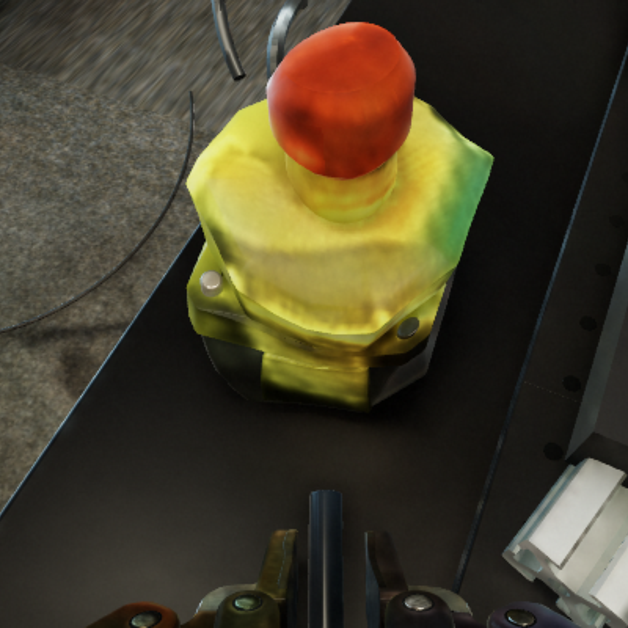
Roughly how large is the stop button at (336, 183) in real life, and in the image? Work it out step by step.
True size ≈ 11.3 cm
Opposite edges: (267, 401), (385, 29)
Apparent size = sqrt((385 - 267)^2 + (401 - 29)^2) = 390 px
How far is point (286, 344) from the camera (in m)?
0.180
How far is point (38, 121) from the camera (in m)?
1.399
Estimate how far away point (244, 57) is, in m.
1.523
